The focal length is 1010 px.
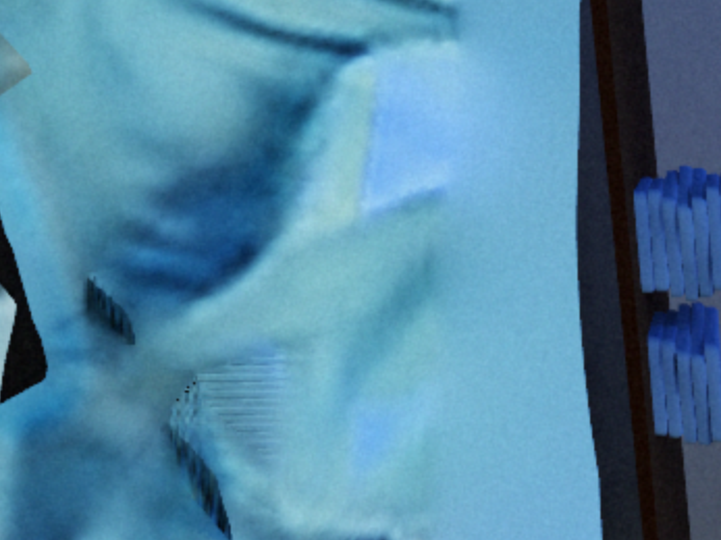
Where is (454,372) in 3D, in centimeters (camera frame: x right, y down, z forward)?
(2.8, 3.1, 31.6)

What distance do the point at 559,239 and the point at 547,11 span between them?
3.56 inches

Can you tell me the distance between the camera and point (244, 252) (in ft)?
0.883

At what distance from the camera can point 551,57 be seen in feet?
1.301

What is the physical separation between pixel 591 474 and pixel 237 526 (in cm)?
22.2

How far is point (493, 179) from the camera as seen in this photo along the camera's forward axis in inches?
13.58

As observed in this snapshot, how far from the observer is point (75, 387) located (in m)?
0.272

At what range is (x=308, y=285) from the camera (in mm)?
278

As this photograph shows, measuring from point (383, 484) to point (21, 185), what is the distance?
0.427 ft

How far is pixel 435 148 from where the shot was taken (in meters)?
0.316

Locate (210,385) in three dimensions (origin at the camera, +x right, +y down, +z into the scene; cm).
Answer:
(-3.7, 2.8, 25.0)

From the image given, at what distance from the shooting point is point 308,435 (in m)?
0.217

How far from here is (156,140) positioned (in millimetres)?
297

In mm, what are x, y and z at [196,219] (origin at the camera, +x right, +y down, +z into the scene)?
(-48, -15, 291)

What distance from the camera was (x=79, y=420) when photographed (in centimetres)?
26.6

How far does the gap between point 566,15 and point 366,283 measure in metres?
0.181
